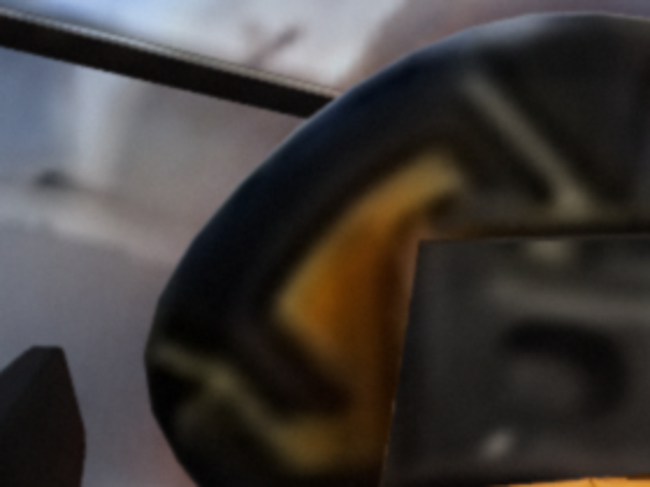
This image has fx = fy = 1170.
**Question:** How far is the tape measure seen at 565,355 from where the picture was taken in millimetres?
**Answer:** 107 mm

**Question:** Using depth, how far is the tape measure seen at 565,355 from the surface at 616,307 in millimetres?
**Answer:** 6 mm

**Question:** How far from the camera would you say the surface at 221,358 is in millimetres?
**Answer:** 113 mm

